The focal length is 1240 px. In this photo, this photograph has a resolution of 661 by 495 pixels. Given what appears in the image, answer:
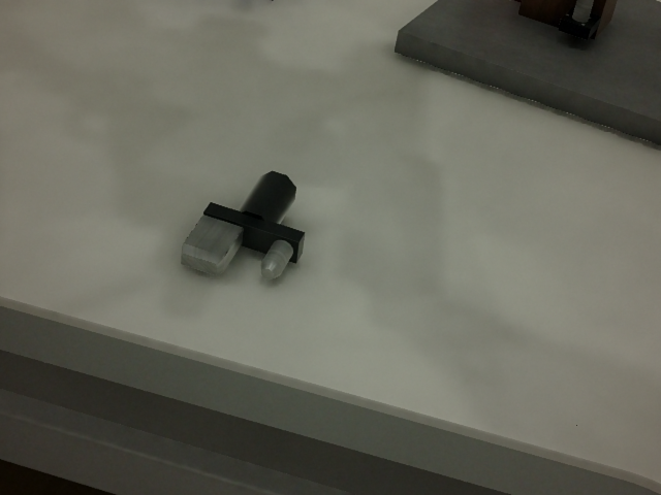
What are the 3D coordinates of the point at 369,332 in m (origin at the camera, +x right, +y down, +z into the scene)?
(0.010, 0.022, 0.319)

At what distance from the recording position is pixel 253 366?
30.0cm

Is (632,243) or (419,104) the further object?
(419,104)

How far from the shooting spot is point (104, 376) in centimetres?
31.3

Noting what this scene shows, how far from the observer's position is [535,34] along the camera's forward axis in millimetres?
475

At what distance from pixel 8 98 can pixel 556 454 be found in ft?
0.677

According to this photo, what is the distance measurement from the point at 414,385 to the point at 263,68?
0.558 ft

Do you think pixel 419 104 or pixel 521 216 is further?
pixel 419 104

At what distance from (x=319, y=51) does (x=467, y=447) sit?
202mm

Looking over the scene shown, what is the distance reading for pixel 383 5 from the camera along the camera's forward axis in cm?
50.2

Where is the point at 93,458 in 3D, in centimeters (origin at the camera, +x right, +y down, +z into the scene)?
(-17.6, 15.7, 91.8)

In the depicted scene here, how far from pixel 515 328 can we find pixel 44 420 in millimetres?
651

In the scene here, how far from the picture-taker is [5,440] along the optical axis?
3.057 feet

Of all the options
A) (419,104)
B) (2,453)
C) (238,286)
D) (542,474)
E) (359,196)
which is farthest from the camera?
(2,453)

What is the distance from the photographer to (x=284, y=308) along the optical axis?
1.054 ft

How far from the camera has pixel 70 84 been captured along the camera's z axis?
0.404m

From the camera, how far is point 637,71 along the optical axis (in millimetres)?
460
